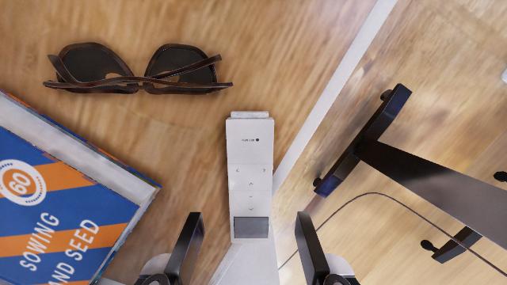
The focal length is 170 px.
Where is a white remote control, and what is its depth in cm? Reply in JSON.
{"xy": [255, 202], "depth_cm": 16.5}
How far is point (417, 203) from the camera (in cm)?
103.8
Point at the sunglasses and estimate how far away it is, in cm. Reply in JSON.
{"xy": [76, 77], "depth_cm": 14.6}
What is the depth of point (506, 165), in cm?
96.8
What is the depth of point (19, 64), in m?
0.145
